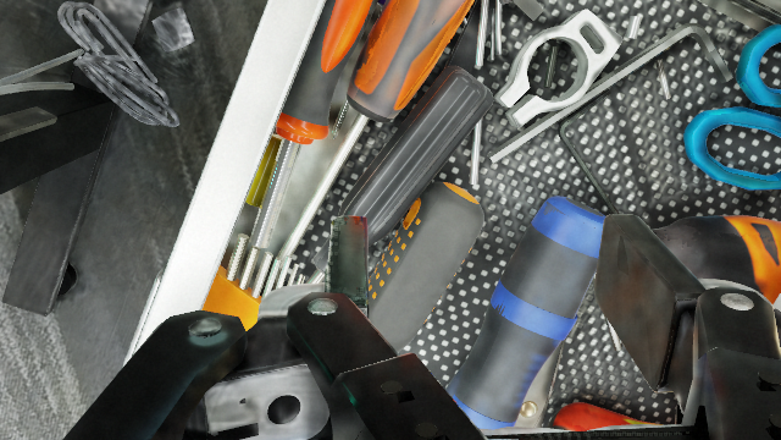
Which way should the end effector shift to line up with the blue handled scissors seen at <731, 175>, left or right?

Right

In the end effector frame, what up/down move lines me up with the silver round clamp seen at <601, 51>?

Up by 1.9 cm

Tell me if the tool tip is pointed at the spot at <550, 103> with no more than 2 cm of miss. (Y/N)

N

How far should you strafe to line up with the silver round clamp seen at <601, 51>?

Right by 7.2 cm

how far forward must the claw go to be level with the silver round clamp seen at <601, 51>

14.2 cm

Gripper-frame vertical error to the spot at <748, 252>?

Down by 5.7 cm

Say whether the spot at <330, 78> is less than 18 cm from the pincer tips. (Y/N)

Y

Does reaching the spot at <748, 252> mean moving the hand left or right?

Right

